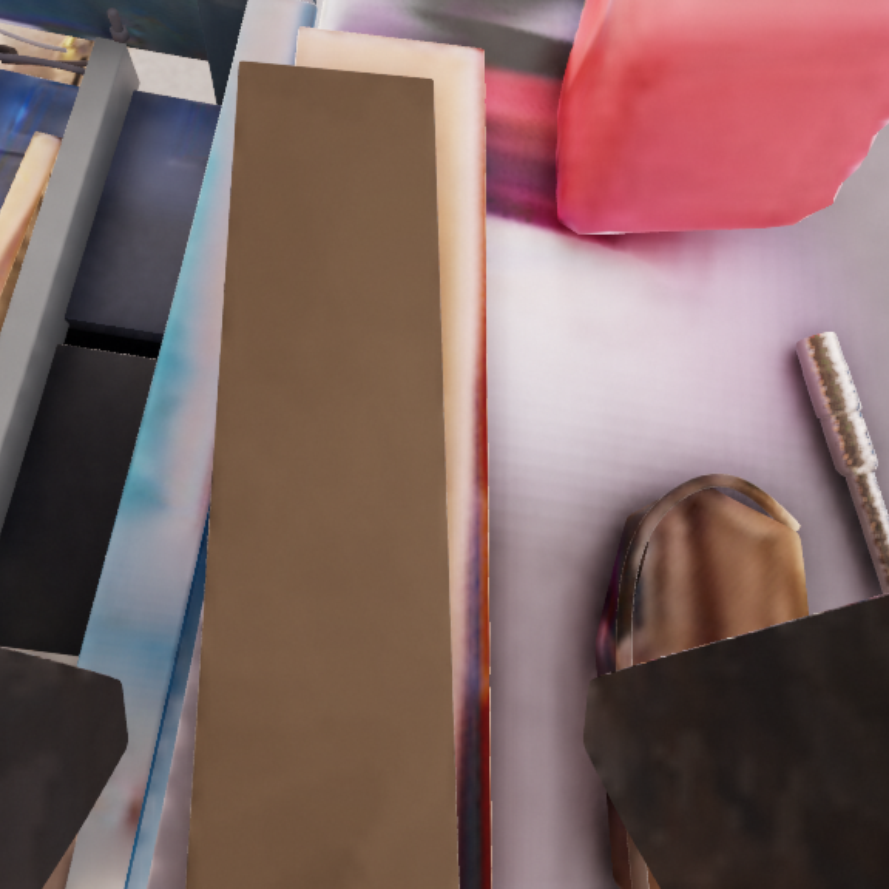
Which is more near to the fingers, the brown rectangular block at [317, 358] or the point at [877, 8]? The brown rectangular block at [317, 358]
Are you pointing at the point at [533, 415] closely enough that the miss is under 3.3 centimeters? No
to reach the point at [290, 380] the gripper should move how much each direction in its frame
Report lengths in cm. Left: 1.7 centimeters, up: 4.4 centimeters and forward: 5.8 centimeters
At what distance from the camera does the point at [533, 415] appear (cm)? 16.8 centimeters
